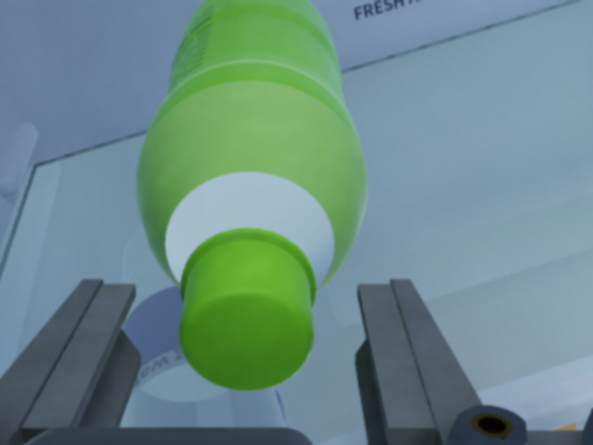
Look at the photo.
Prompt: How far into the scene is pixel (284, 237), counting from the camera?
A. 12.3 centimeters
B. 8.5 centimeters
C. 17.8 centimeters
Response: C

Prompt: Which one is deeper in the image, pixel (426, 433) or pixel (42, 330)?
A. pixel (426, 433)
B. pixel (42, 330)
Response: B

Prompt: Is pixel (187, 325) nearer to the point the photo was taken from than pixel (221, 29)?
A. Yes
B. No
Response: A

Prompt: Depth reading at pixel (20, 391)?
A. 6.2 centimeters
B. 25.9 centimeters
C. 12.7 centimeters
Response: C

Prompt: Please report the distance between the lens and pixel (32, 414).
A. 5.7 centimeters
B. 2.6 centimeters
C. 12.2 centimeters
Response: C

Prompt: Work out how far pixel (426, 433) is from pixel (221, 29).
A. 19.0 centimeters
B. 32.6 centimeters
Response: A

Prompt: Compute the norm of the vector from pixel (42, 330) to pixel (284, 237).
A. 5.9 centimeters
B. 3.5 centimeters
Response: A

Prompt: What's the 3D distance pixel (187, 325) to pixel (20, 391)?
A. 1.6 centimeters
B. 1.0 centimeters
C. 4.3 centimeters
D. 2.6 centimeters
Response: C

